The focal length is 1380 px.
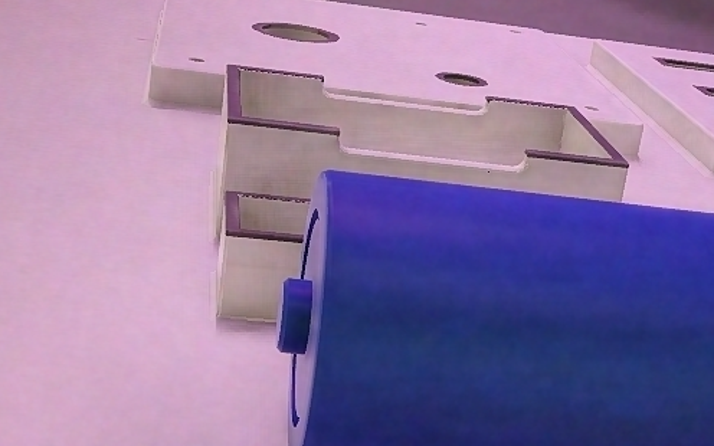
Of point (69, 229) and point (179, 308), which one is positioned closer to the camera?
point (179, 308)

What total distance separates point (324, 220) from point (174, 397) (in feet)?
0.12

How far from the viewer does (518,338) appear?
0.462 feet

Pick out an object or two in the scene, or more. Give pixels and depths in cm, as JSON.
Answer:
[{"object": "large blue cylinder", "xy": [703, 369], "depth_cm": 14.3}]

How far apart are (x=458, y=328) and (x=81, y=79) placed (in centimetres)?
19.1

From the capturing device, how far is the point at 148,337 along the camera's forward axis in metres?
0.18

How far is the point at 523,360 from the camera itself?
0.14 meters

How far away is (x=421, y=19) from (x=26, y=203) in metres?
0.19

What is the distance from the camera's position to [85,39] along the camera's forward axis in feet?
1.15

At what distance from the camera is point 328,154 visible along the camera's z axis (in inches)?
8.68

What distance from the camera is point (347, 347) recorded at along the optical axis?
0.14 metres

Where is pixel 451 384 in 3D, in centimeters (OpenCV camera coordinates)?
(1.0, 1.7, 14.1)

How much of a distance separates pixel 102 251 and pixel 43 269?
12 mm

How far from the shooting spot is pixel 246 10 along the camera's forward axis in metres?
0.37

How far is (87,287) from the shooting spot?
0.653 feet

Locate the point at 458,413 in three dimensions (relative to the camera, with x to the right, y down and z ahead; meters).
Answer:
(0.010, 0.020, 0.142)

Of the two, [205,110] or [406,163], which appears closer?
[406,163]

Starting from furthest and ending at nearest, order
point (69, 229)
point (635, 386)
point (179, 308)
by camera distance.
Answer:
point (69, 229)
point (179, 308)
point (635, 386)
